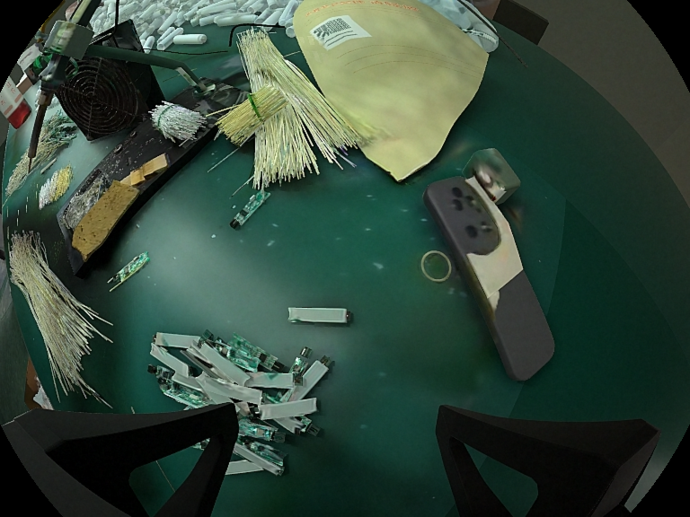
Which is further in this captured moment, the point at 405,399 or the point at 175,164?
the point at 175,164

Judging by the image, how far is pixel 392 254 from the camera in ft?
0.562

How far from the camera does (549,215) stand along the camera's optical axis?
19.9cm

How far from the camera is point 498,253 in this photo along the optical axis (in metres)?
0.163

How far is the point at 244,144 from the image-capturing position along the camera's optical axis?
0.651ft

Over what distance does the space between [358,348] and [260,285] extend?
0.232ft

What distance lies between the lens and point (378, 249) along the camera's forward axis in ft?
0.563

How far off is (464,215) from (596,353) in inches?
7.40

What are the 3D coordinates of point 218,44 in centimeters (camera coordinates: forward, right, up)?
(28.2, -19.7, 33.4)

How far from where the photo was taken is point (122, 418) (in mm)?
38

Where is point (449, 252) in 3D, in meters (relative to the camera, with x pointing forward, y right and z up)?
(0.175, 0.073, 0.004)

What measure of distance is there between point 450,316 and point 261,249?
0.130 metres

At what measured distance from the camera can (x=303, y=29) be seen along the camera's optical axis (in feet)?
0.606

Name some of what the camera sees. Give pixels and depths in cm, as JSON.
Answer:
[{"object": "elongated dark-grey cream bar", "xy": [478, 235], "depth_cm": 16.8}, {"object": "small green circuit board", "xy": [239, 343], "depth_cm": 14.2}, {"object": "grey flat slab", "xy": [218, 382], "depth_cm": 12.4}]

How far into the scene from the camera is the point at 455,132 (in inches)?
8.83

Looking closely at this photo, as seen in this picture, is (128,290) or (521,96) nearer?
(128,290)

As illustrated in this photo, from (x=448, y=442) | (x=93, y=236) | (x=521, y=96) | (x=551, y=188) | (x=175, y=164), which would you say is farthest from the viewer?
(x=521, y=96)

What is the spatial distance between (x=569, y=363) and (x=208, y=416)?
0.244 meters
